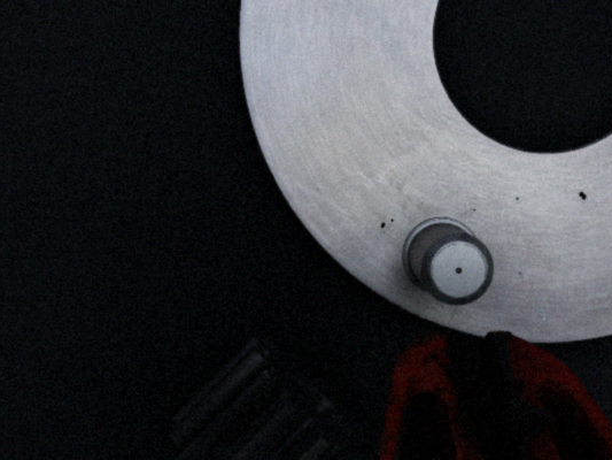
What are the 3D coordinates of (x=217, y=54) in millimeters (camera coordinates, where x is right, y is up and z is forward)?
(-20, 41, 188)

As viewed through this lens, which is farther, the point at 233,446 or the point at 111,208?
the point at 111,208

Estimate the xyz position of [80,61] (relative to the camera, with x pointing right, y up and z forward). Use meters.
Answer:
(-0.052, 0.039, 0.189)

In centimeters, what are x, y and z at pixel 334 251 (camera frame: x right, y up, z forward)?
(0.6, -0.5, 18.2)

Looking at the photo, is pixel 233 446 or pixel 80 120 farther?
pixel 80 120

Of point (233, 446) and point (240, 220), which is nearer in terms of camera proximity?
point (233, 446)

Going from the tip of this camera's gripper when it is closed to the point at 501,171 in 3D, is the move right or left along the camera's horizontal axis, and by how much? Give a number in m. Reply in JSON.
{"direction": "right", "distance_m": 0.025}

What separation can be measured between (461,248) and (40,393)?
108 millimetres

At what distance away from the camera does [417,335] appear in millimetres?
191

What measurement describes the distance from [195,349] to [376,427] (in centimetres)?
4.7

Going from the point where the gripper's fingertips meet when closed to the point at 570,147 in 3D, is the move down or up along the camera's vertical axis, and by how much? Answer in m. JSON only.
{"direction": "up", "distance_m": 0.037}

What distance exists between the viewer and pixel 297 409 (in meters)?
0.153

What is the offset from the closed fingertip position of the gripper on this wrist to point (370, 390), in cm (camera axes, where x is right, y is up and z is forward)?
(-0.3, -2.0, 9.8)

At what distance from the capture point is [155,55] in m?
0.188

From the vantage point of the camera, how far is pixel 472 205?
0.180 meters

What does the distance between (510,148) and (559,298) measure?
0.036 m

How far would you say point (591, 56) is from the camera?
0.185m

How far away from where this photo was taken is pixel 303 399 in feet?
0.534

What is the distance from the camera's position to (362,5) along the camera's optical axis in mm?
178

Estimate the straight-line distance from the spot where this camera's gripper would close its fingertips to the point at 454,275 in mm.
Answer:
62

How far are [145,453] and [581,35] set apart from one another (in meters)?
0.143

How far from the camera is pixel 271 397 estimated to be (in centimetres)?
15.8

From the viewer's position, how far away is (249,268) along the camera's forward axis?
7.53 inches

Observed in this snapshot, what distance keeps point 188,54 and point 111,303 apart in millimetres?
61

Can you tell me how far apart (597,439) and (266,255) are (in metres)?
0.125
